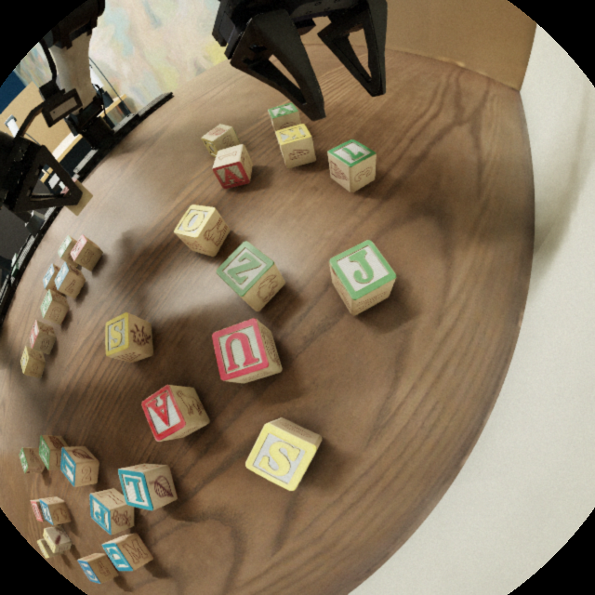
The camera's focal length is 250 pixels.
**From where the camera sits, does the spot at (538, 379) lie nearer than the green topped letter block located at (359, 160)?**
Yes.

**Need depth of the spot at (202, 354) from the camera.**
Roughly 6.8in.

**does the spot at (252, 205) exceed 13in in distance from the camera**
No.

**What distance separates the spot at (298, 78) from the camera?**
Roughly 4.2in.

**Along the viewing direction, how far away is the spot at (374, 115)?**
Roughly 9.5in.

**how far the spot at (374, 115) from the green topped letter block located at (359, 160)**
Roughly 5.6in.

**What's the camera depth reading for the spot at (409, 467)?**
Roughly 4.7in.

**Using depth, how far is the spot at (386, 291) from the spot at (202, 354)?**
Roughly 5.3in.

